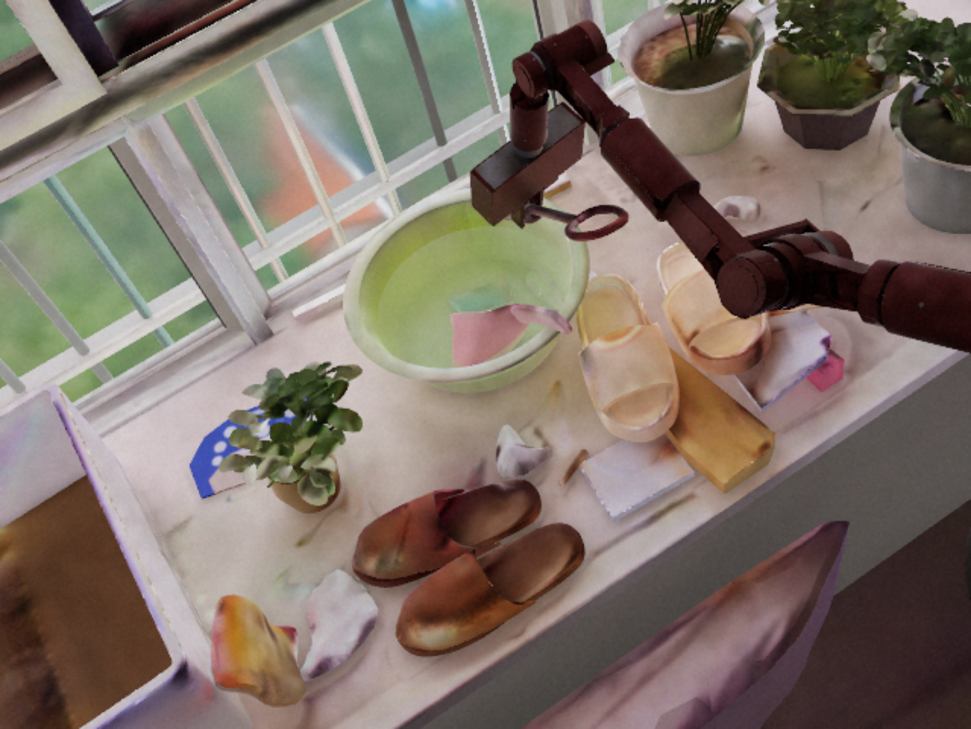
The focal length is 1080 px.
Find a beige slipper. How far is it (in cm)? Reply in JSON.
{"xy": [622, 368], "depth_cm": 144.2}
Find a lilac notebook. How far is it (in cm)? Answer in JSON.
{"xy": [613, 474], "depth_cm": 145.4}
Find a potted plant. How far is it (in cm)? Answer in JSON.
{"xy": [707, 67], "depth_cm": 170.0}
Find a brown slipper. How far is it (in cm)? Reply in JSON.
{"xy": [457, 600], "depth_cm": 134.3}
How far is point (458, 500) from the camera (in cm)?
148.1
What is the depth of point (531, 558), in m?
1.405
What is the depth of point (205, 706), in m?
1.236
